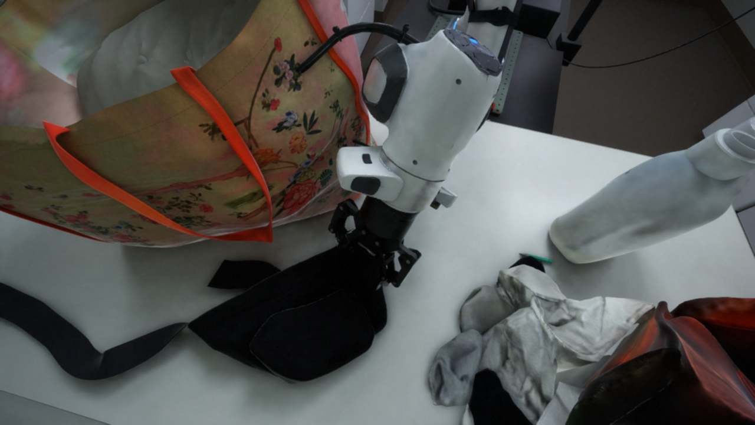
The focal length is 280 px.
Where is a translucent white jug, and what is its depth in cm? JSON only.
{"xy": [677, 205], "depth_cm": 36.8}
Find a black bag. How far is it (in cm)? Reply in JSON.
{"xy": [346, 317], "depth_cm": 42.5}
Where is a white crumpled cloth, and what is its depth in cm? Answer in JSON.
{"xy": [574, 344], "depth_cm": 35.4}
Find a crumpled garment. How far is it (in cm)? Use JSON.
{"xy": [528, 355], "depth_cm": 39.2}
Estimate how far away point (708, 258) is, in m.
0.573
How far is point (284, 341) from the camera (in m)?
0.378
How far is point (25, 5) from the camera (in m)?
0.358
